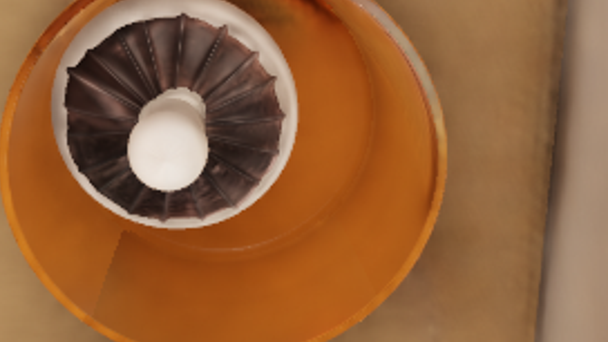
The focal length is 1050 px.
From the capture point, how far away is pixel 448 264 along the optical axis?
0.757ft

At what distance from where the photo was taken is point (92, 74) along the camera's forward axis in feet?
0.60

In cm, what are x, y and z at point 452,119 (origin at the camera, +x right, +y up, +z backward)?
(3.1, 1.1, -22.0)

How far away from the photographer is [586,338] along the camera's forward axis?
0.21m

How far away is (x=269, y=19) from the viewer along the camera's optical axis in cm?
20.5

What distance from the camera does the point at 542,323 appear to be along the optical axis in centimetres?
23.8

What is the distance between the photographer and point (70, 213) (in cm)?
20.3

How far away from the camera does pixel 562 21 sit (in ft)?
0.71

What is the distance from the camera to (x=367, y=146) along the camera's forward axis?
0.22m

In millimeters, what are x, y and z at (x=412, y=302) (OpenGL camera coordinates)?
(24, -29, -233)

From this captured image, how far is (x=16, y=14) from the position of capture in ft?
0.67

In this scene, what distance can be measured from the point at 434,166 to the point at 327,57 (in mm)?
36

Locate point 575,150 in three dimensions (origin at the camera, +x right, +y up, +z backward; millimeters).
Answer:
(54, 4, -212)
